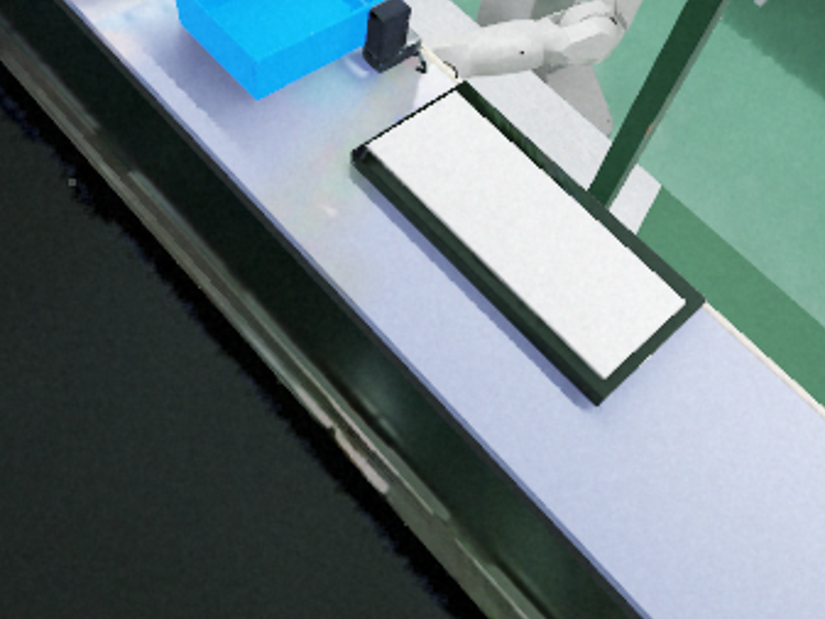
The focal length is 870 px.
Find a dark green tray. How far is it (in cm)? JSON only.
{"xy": [471, 270], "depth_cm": 127.1}
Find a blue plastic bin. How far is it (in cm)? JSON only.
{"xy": [270, 11], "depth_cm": 151.1}
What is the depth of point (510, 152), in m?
1.384
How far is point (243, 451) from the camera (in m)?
1.512
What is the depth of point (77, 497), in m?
1.426
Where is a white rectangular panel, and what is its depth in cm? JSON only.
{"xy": [554, 285], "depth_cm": 126.7}
